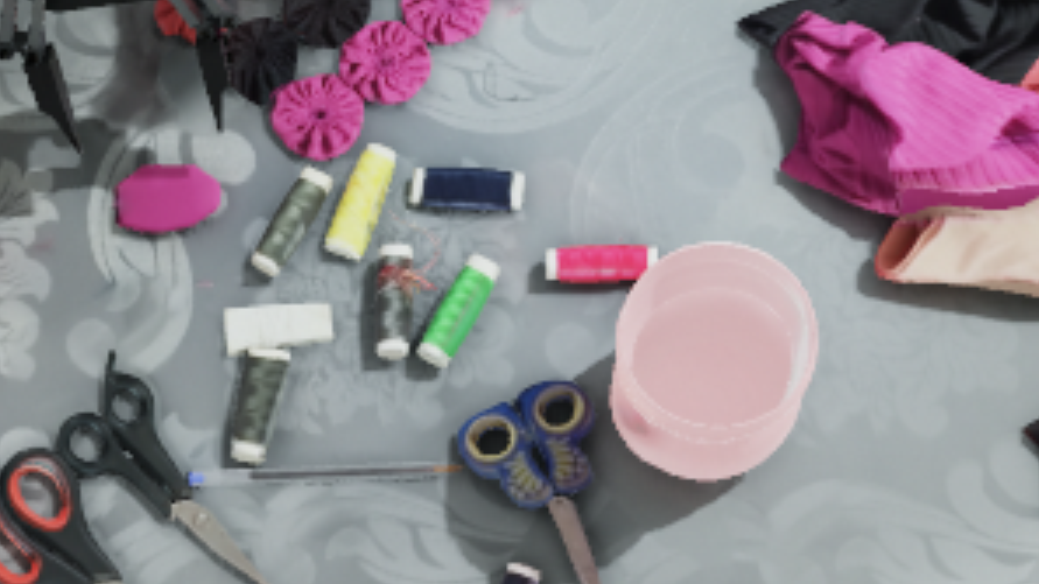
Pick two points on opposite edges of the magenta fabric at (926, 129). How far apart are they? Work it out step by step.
True span ≈ 8.2 cm
Endpoints: (902, 212), (949, 56)
Apparent span = √((949 - 902)² + (212 - 56)²) = 163 px
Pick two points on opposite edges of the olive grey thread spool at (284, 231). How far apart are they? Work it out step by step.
True span ≈ 6.0 cm
Endpoints: (262, 268), (321, 173)
Apparent span = √((321 - 262)² + (268 - 173)²) = 112 px
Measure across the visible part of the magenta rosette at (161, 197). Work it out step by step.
True span ≈ 5.8 cm
Endpoints: (112, 197), (219, 197)
Apparent span = 219 - 112 = 107 px
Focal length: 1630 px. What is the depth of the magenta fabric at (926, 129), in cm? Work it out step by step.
Depth = focal length · true span / apparent span = 1630 · 8.2 / 163 = 82.0 cm
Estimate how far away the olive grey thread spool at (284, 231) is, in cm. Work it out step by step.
Depth = focal length · true span / apparent span = 1630 · 6.0 / 112 = 87.3 cm
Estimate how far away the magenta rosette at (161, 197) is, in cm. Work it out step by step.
Depth = focal length · true span / apparent span = 1630 · 5.8 / 107 = 88.4 cm
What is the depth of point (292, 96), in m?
0.886
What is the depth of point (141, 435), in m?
0.847
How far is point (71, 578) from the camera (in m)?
0.830
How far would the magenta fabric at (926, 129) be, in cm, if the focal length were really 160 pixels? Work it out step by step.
Depth = focal length · true span / apparent span = 160 · 8.2 / 163 = 8.0 cm
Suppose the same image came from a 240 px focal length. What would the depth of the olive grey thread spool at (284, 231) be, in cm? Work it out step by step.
Depth = focal length · true span / apparent span = 240 · 6.0 / 112 = 12.9 cm
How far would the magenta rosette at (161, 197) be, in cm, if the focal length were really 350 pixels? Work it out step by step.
Depth = focal length · true span / apparent span = 350 · 5.8 / 107 = 19.0 cm
